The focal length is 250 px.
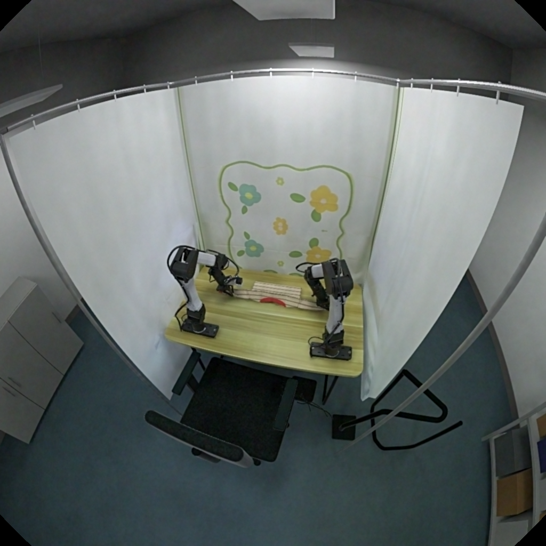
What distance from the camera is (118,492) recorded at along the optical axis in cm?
101.3

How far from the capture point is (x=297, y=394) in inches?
49.20

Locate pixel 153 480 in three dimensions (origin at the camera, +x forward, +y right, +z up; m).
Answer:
(1.139, -0.803, -1.392)

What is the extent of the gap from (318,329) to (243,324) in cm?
37.8

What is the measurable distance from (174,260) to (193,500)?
1.500 metres

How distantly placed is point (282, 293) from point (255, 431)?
764 mm

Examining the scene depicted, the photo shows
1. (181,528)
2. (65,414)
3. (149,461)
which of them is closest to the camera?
(181,528)

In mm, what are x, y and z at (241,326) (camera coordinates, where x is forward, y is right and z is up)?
(1258, -159, -271)

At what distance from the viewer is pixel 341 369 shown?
41.54 inches

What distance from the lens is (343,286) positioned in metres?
0.888

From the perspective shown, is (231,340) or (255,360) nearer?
(255,360)

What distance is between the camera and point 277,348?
3.792 feet

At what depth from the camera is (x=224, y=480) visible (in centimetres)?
119.8

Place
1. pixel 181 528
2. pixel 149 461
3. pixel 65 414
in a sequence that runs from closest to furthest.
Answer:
1. pixel 181 528
2. pixel 149 461
3. pixel 65 414

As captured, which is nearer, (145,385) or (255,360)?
(255,360)

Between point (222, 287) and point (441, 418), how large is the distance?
134.3 centimetres

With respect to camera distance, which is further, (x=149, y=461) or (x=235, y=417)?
(x=149, y=461)

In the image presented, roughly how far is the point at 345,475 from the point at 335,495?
15.2cm

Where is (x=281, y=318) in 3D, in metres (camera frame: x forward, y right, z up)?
(1.290, 0.043, -0.237)

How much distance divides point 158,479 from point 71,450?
827 millimetres

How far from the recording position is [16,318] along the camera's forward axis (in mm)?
1159

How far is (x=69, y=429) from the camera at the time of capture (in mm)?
1288

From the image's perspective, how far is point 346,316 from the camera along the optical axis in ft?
4.214
